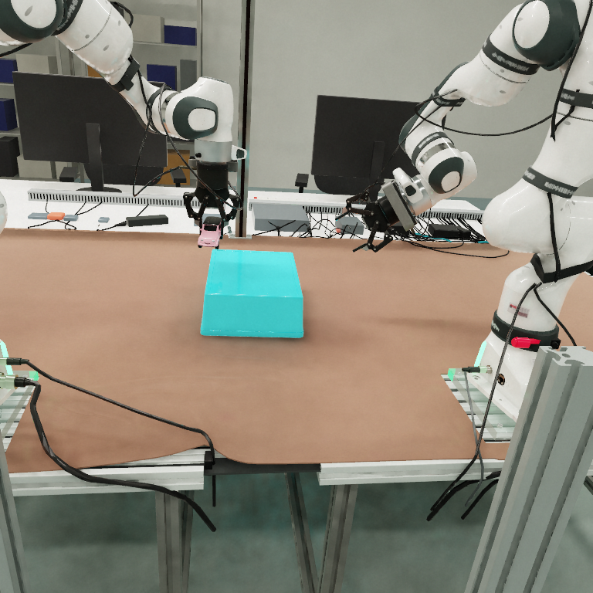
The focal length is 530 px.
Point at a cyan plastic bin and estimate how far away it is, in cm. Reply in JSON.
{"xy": [250, 281], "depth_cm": 129.8}
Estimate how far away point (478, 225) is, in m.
2.369
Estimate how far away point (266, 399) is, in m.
1.036
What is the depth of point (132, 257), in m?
1.666
